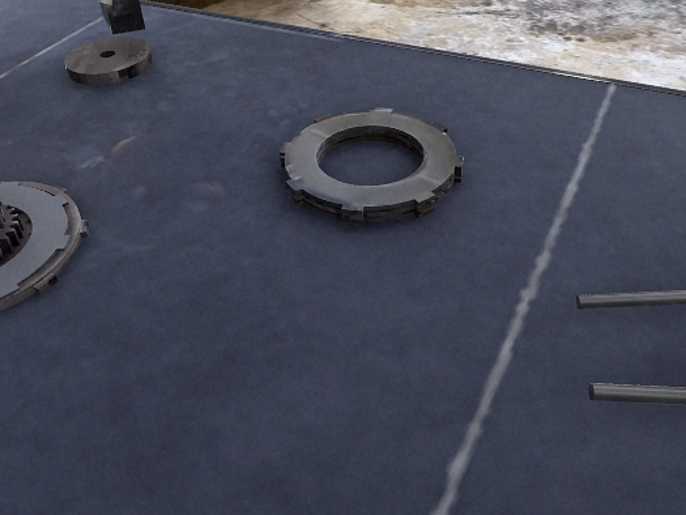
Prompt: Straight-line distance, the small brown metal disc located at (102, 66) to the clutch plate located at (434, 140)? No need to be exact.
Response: ~26 cm

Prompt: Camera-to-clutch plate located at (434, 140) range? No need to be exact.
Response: ~41 cm

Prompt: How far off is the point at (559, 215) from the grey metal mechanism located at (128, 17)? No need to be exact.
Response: ~34 cm

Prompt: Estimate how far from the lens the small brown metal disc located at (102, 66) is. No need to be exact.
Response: ~51 cm

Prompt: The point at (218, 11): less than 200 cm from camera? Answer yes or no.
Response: Yes

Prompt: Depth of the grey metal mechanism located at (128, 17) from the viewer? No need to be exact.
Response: ~51 cm

